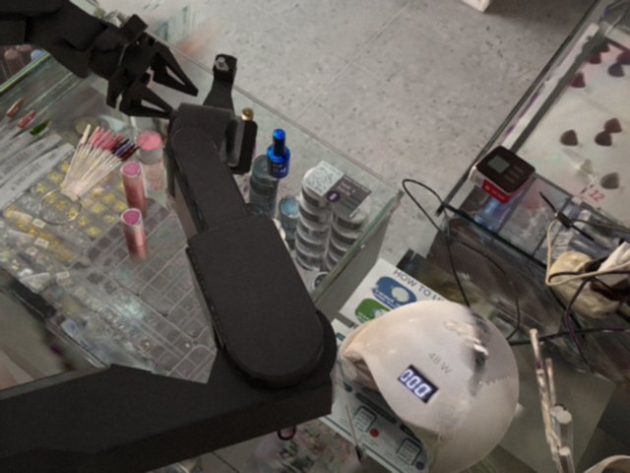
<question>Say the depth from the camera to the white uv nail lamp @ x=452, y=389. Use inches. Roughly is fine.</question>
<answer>approx. 33 inches</answer>
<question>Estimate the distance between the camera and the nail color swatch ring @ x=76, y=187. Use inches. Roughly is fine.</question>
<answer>approx. 41 inches</answer>
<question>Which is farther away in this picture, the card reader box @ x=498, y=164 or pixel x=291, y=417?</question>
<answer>the card reader box @ x=498, y=164</answer>
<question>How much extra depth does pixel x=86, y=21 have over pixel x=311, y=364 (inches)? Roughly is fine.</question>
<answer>approx. 18 inches</answer>
